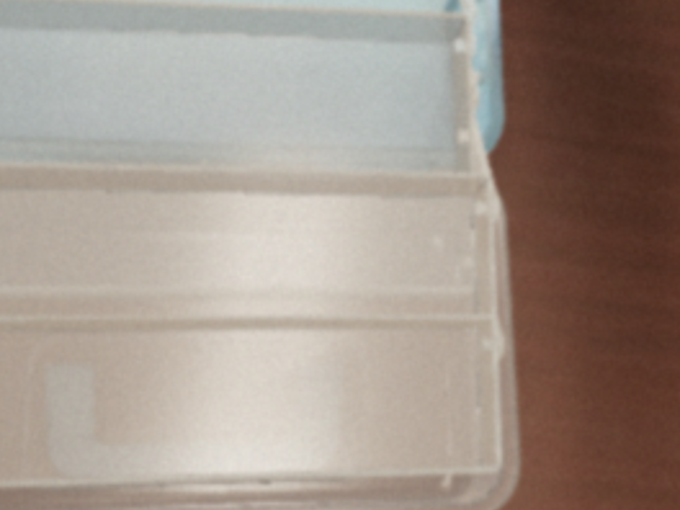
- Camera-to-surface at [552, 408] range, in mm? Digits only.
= 570
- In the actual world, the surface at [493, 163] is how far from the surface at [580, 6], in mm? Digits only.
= 102
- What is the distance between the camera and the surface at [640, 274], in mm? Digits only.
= 591
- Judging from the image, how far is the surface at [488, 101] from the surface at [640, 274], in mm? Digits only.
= 125
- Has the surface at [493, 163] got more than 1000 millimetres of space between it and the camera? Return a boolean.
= False
